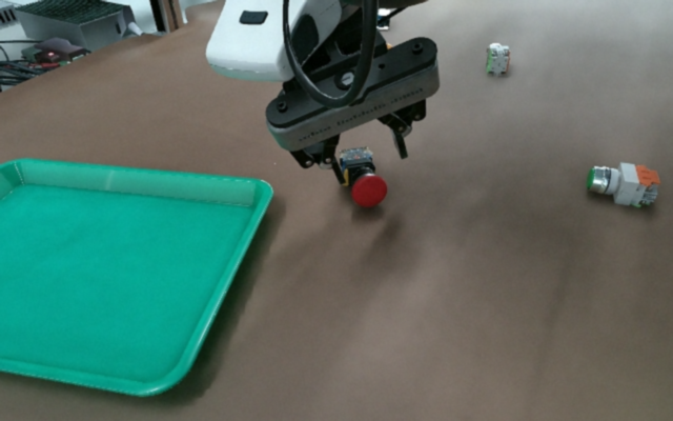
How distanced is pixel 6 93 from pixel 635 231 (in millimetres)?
898

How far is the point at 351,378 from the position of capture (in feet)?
1.146

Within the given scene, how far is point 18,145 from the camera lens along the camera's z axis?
63.0cm

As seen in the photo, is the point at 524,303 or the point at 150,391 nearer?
the point at 150,391

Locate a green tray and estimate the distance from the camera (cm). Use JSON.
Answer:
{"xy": [72, 238], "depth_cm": 47.6}

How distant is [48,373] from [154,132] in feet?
1.296

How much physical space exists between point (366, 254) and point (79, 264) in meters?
0.276

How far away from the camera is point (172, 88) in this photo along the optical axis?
75.8 centimetres

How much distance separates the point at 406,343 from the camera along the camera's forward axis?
372 millimetres

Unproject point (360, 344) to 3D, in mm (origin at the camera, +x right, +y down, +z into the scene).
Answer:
(19, 108, 372)

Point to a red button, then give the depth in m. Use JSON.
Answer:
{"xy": [366, 183], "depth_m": 0.483}

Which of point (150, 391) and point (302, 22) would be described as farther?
point (150, 391)

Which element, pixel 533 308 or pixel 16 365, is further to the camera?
pixel 533 308

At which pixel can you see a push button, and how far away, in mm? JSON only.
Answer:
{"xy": [633, 177], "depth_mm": 486}

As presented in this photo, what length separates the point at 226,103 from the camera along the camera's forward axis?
2.333ft

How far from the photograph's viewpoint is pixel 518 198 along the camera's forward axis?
1.679 ft

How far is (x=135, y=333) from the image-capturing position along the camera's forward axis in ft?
1.256

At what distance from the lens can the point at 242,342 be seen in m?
0.377

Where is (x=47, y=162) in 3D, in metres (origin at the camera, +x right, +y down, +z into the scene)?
(-0.337, -0.056, 0.542)

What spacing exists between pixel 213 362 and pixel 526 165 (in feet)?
1.369
